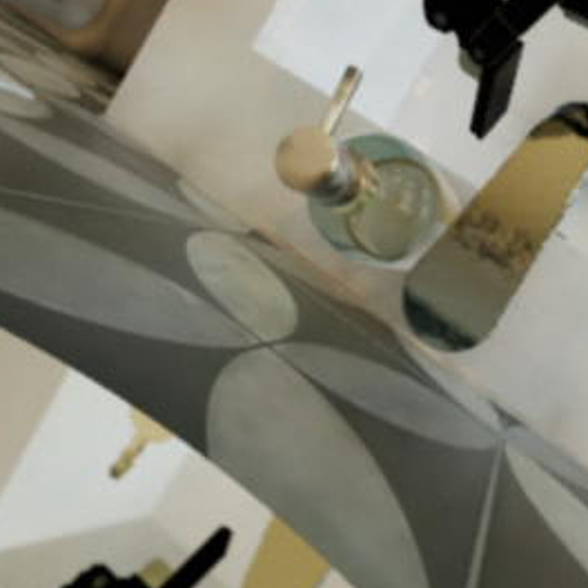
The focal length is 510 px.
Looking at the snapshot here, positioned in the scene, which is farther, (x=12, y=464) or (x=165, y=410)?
(x=165, y=410)

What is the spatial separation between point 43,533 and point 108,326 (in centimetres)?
9.6

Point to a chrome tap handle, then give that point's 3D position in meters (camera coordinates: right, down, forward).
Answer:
(531, 194), at (0.101, -0.042, 0.198)

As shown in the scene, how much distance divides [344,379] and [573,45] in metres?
0.41

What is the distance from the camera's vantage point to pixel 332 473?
0.538 feet

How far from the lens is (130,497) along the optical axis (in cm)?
10.0

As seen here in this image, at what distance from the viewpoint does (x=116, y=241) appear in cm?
24.6

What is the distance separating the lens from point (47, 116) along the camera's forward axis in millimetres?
388

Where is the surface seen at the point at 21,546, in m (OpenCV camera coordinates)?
(-0.036, 0.035, 0.083)

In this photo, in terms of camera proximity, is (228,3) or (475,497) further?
(228,3)

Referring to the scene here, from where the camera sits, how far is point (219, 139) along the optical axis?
449 millimetres

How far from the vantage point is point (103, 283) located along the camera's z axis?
20.1cm

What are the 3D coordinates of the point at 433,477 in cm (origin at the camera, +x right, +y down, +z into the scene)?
(5.6, 7.1, 19.6)

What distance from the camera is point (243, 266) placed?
1.040 ft

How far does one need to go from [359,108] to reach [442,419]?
1.120 ft

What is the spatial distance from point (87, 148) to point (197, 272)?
6.42 inches

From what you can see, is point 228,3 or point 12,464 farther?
point 228,3

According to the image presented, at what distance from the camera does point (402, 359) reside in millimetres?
319

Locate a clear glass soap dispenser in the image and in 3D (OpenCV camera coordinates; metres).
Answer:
[404,212], at (0.058, -0.042, 0.251)
